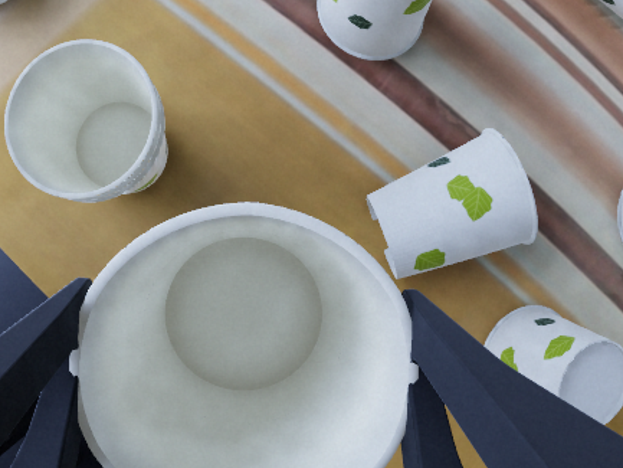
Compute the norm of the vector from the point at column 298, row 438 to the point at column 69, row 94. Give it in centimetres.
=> 21.6 centimetres
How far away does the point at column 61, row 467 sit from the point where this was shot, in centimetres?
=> 8.7 centimetres
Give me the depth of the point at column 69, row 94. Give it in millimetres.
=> 261 millimetres
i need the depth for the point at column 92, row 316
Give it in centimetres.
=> 9.9 centimetres
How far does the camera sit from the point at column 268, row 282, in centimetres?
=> 17.9 centimetres
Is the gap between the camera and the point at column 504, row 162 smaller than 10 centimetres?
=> no
